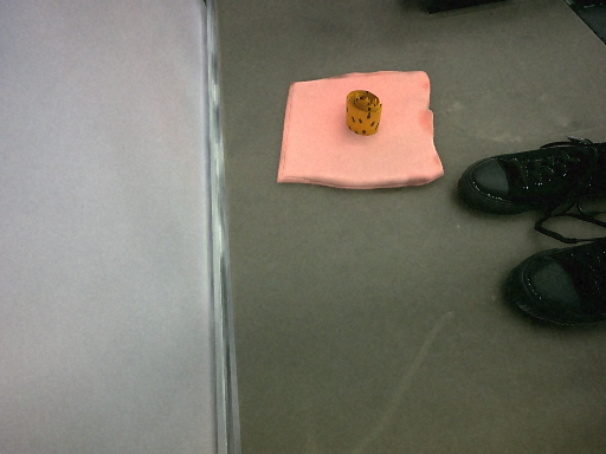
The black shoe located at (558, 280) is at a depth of 35.9 centimeters.
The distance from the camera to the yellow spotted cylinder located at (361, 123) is 49.9 centimeters.
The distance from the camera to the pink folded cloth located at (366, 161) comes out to 49.9 centimeters.
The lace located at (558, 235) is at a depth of 39.9 centimeters.
